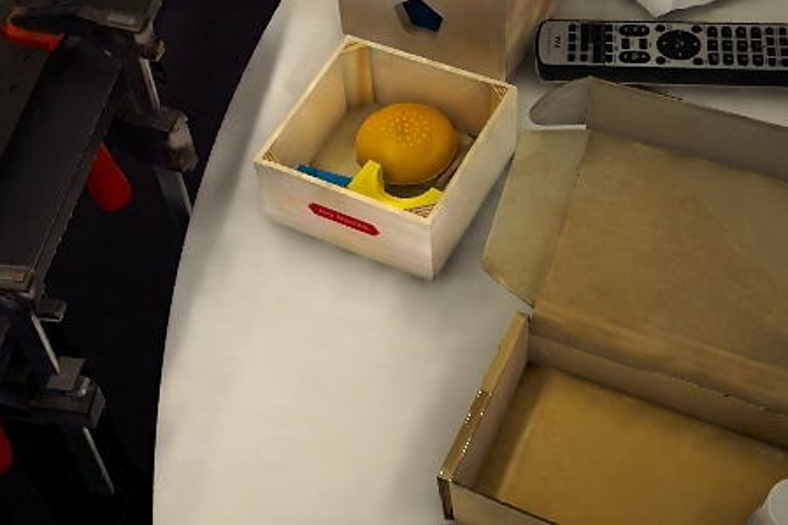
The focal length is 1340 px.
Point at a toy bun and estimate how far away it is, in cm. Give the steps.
Location: (415, 150)
Opposite edges: (356, 143), (456, 143)
Size in pixels = 456 - 356 = 100 px
True size ~ 7.0 cm
Depth = focal length * true size / size in pixels = 1340 * 7.0 / 100 = 93.8 cm
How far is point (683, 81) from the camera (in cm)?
95.5
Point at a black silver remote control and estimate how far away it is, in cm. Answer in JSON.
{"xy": [671, 44], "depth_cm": 96.3}
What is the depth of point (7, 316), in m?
0.727
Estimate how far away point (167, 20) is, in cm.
222.0
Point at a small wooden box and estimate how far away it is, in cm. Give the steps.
Location: (467, 100)
Opposite edges: (288, 112), (489, 190)
Size in pixels = sqrt((489 - 288)**2 + (190 - 112)**2) = 216 px
True size ~ 14.8 cm
Depth = focal length * true size / size in pixels = 1340 * 14.8 / 216 = 91.8 cm
